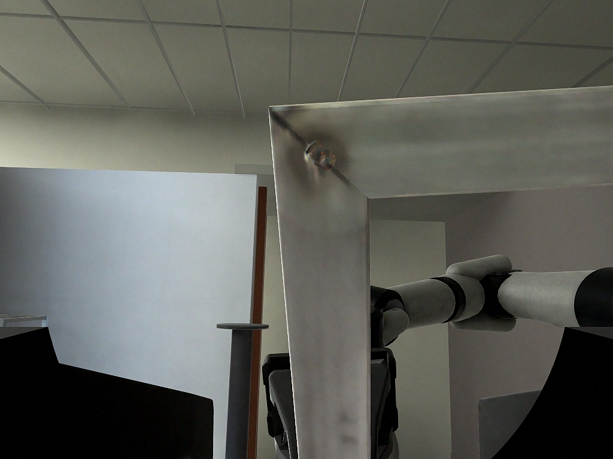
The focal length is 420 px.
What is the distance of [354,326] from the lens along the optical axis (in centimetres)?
19.6

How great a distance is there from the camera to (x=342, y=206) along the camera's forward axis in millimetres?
175

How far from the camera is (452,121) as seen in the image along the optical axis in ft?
0.536

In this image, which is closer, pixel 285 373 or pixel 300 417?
pixel 300 417

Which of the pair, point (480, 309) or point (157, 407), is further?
point (480, 309)

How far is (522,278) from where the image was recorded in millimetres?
587

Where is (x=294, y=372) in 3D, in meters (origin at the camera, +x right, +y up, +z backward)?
(-0.006, -0.070, -0.206)

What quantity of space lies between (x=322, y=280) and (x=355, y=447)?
0.334 feet

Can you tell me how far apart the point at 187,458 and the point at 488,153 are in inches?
5.94

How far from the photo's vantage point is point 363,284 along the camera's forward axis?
189 mm

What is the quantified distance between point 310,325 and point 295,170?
74 mm

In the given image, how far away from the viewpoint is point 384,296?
45.7 centimetres

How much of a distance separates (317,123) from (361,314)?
0.089 meters

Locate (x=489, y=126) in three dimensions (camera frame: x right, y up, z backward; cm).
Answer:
(7.1, 4.0, -16.4)

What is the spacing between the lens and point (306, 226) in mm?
179

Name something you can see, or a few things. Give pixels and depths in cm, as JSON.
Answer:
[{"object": "black cross base stand", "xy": [239, 329], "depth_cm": 197.2}]

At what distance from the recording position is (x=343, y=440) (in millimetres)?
222

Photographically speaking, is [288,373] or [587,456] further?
[288,373]
